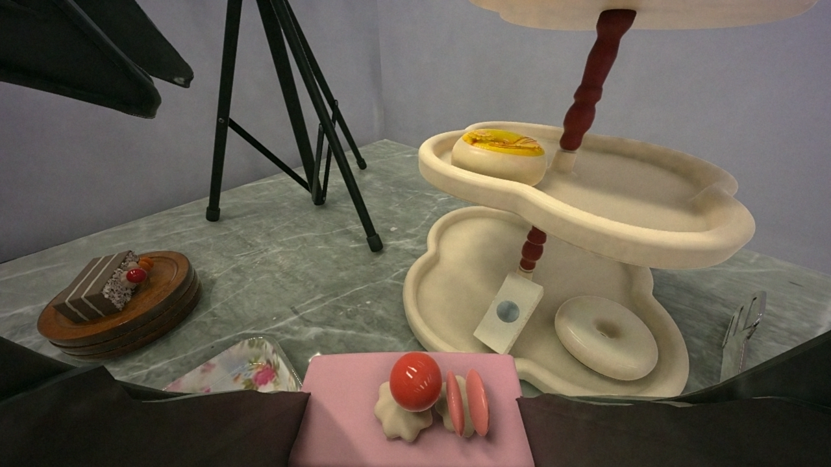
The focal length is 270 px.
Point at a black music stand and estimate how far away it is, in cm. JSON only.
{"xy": [295, 40], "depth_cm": 28.3}
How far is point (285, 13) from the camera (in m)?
0.277
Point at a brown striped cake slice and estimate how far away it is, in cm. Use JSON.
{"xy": [96, 299], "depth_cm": 22.9}
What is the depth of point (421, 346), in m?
0.245
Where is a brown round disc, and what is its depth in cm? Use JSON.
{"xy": [164, 272], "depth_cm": 28.4}
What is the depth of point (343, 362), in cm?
8.3
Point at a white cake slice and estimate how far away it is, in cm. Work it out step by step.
Position in the image: (520, 304)
Edges: (489, 346), (528, 279)
Size in pixels = √((528 − 489)² + (346 − 279)²) = 78 px
Physical size ≈ 6.3 cm
Distance from the camera = focal length × physical size ÷ size in pixels = 270 × 6.3 ÷ 78 = 21.8 cm
